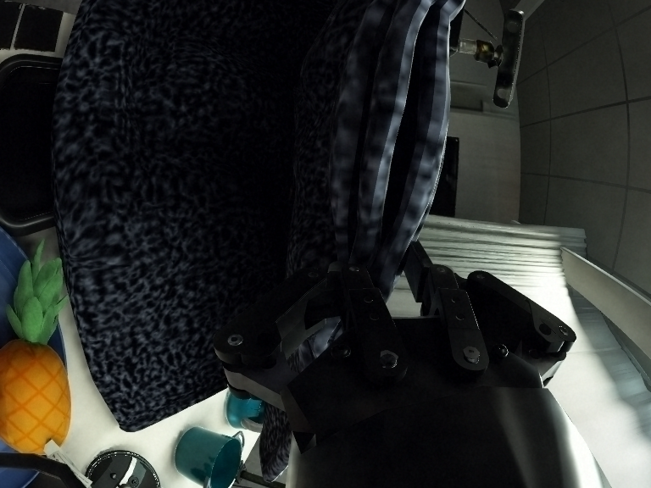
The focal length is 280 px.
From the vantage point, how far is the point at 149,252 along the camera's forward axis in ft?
0.738

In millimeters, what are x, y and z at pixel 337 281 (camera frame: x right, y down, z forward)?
(6, 17, 126)

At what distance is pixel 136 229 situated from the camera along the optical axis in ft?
0.688

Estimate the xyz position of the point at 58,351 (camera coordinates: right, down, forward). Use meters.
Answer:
(-0.243, 0.098, 0.161)

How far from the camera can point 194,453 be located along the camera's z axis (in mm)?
327

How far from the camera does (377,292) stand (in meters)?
0.100

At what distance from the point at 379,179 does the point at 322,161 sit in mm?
105

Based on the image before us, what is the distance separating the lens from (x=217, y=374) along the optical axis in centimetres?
32.0

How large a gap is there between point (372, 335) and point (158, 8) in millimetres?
320

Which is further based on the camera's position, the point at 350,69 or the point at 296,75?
the point at 296,75

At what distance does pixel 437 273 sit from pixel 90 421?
38.5 cm

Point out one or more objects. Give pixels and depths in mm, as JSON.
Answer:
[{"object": "plush pineapple", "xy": [32, 318], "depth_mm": 123}, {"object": "teal pot", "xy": [211, 457], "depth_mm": 326}]

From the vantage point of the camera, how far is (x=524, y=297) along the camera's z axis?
0.321ft

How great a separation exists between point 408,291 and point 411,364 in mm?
1759

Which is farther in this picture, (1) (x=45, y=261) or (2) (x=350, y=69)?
(1) (x=45, y=261)

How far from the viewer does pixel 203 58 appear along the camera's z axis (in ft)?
0.746

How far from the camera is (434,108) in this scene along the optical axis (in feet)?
0.335

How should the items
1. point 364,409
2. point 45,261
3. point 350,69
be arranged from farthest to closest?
point 45,261
point 350,69
point 364,409
